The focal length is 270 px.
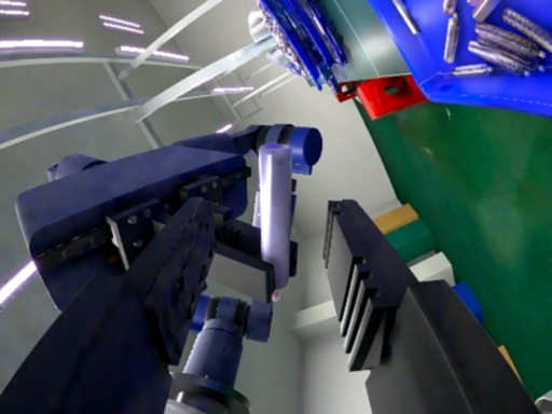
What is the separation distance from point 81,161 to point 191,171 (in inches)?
5.07

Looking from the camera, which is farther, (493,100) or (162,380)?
(493,100)

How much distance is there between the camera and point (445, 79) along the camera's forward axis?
235 mm

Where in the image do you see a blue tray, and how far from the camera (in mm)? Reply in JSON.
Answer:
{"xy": [314, 9], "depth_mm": 554}

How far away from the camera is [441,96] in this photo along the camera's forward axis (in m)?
0.23

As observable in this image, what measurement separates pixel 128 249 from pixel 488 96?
257 mm

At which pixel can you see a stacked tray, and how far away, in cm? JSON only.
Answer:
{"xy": [311, 31], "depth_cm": 62.4}

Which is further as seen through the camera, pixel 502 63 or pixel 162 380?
pixel 502 63

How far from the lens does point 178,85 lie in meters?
1.34

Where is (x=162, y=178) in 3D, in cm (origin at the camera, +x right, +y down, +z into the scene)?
(-6.2, -1.6, 13.7)

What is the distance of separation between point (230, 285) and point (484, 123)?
1790 mm

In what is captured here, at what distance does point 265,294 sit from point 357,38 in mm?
572

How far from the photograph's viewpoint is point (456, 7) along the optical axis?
0.470 feet

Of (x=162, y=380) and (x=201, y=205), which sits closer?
(x=162, y=380)

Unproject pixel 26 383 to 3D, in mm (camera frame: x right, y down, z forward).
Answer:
(-23, 16, 13)

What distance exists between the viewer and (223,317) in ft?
1.65

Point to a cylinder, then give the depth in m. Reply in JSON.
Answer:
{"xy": [274, 232], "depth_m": 0.092}

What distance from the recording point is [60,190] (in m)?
0.12

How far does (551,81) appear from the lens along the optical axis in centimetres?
8.9

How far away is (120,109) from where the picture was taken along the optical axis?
51.22 inches
